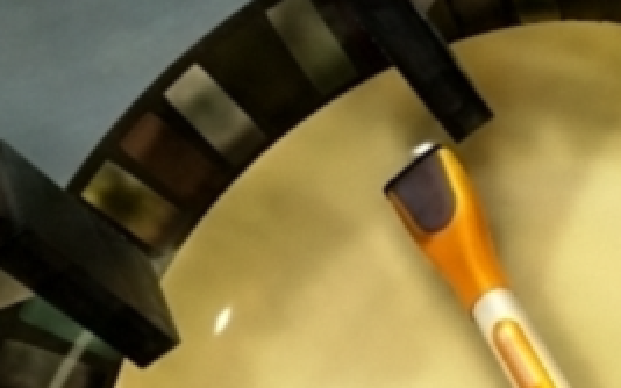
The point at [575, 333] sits 0.293 metres from the camera.
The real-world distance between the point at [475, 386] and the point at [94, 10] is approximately 0.213 metres.
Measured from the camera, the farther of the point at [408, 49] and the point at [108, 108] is the point at [108, 108].
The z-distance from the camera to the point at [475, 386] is 0.301 metres.
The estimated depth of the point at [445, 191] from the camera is 0.317 metres.
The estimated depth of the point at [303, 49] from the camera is 0.333 metres.
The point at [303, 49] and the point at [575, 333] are 0.092 metres apart.
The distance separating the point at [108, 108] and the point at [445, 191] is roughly 0.146 metres.
